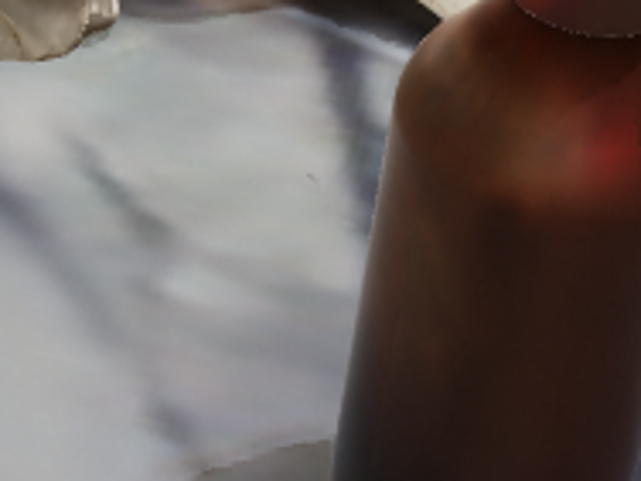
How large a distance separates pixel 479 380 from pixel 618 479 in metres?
0.035

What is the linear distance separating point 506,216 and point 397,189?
0.020m

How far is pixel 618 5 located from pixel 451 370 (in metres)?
0.060

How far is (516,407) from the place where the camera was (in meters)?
0.372

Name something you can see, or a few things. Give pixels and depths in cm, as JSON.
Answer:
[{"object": "brown bottle", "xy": [519, 414], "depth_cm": 37.2}]

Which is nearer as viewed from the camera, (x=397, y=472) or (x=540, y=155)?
(x=540, y=155)

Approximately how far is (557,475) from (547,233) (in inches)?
1.82

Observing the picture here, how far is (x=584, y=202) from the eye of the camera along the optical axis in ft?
1.145

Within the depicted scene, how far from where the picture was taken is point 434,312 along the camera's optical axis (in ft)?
1.205

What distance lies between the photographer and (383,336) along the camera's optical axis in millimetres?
379

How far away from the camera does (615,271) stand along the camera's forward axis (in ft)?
1.172

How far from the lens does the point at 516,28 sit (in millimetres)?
351

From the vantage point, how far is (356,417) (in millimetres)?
394

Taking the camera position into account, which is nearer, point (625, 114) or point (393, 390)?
point (625, 114)

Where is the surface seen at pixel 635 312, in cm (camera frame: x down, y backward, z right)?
(1.0, -36.5, 4.3)

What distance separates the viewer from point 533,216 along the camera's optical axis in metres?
0.350

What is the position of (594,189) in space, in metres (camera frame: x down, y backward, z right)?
(-0.007, -0.349, 0.036)
